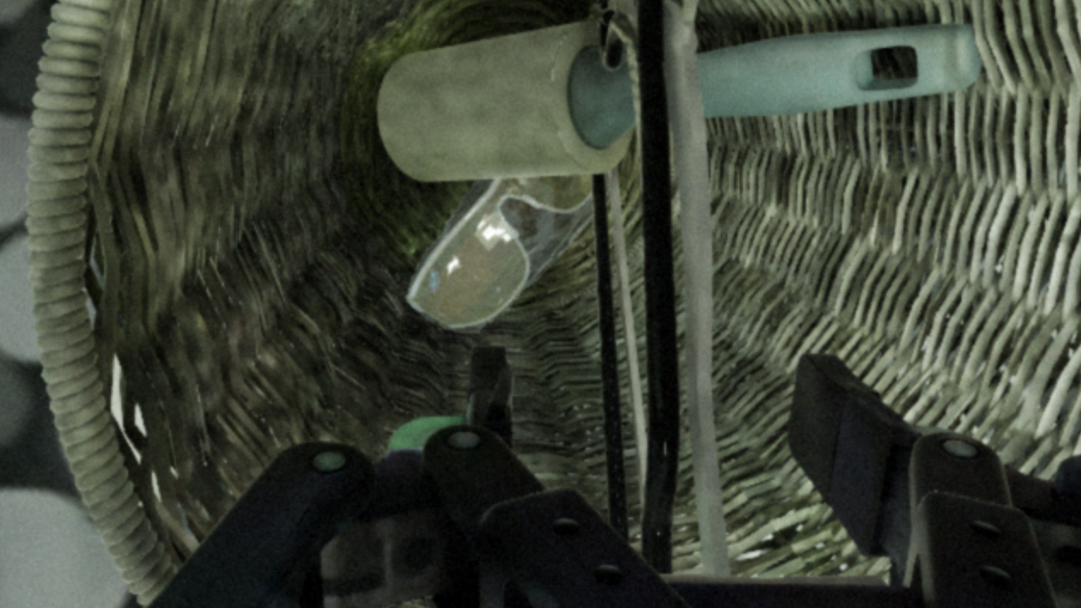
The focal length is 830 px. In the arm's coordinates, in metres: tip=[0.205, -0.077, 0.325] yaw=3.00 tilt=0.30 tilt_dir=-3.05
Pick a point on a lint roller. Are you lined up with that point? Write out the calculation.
Lint roller: at (432, 105)
Going straight down, the gripper lands at: (395, 195)
Offset right in the image ≈ 0.006 m
Offset up in the image ≈ 0.047 m
Image right, in the arm's axes = (cos(yaw), sin(yaw)) = (cos(3.00), sin(3.00)) = (-0.990, 0.141)
Image up, in the arm's axes = (-sin(yaw), cos(yaw)) = (-0.141, -0.990)
Move = offset right · image right + offset up · image up = 0.006 · (-0.990, 0.141) + 0.047 · (-0.141, -0.990) = (-0.013, -0.046) m
Target = tip + move = (0.205, -0.077) + (-0.013, -0.046) = (0.192, -0.123) m
Length of the move = √((-0.013)² + (-0.046)²) = 0.048 m
Lined up (within 0.02 m)? 0.048 ≥ 0.02, so no
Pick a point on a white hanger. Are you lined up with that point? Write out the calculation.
White hanger: at (687, 76)
Going straight down, the gripper lands at: (395, 195)
Offset right in the image ≈ 0.011 m
Offset up in the image ≈ 0.062 m
Image right, in the arm's axes = (cos(yaw), sin(yaw)) = (cos(3.00), sin(3.00)) = (-0.990, 0.141)
Image up, in the arm's axes = (-sin(yaw), cos(yaw)) = (-0.141, -0.990)
Move = offset right · image right + offset up · image up = 0.011 · (-0.990, 0.141) + 0.062 · (-0.141, -0.990) = (-0.020, -0.060) m
Target = tip + move = (0.205, -0.077) + (-0.020, -0.060) = (0.185, -0.137) m
Length of the move = √((-0.020)² + (-0.060)²) = 0.063 m
Lined up (within 0.02 m)? 0.063 ≥ 0.02, so no
